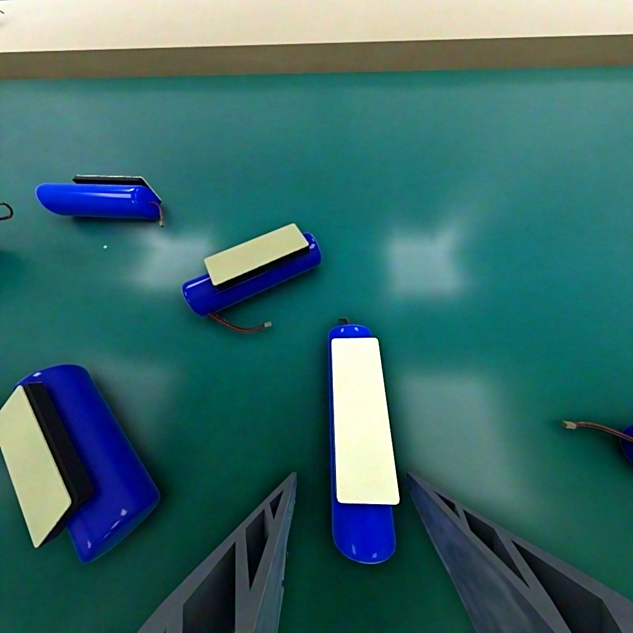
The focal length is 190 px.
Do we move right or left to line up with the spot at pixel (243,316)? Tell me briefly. Left, no doubt.
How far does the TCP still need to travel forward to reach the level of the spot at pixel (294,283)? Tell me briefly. About 38 millimetres.
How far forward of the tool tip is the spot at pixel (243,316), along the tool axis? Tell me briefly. Looks like 31 millimetres.
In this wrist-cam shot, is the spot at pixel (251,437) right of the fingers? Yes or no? no
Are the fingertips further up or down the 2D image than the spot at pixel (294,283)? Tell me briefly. In the 2D image, the fingertips appear further down.
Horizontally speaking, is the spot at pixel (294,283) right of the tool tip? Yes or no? no
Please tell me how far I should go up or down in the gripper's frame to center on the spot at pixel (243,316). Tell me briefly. Should be 55 millimetres up.
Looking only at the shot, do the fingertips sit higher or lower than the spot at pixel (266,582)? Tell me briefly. The fingertips are higher in the shot.
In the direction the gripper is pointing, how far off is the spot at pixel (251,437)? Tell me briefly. 9 millimetres or so.
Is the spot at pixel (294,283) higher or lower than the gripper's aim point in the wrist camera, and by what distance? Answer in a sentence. Nudge it 72 millimetres up.
